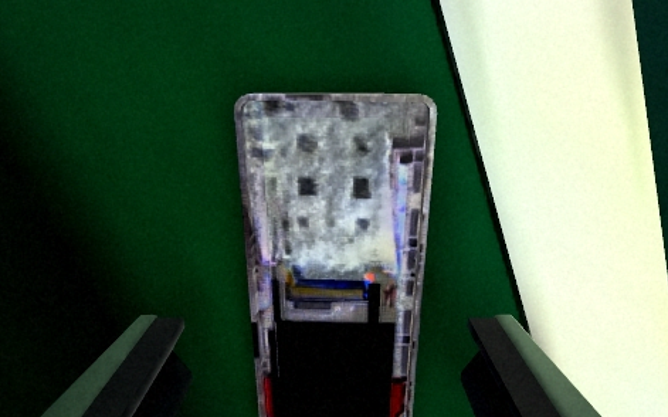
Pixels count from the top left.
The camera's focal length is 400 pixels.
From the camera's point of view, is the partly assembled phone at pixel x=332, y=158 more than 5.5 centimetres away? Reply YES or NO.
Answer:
YES.
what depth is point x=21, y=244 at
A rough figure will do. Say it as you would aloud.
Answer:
Fourteen centimetres.
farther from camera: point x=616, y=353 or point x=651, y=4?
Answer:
Point x=616, y=353.
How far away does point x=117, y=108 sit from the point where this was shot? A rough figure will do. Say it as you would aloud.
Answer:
Thirteen centimetres.
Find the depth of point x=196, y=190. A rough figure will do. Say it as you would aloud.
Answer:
Thirteen centimetres.
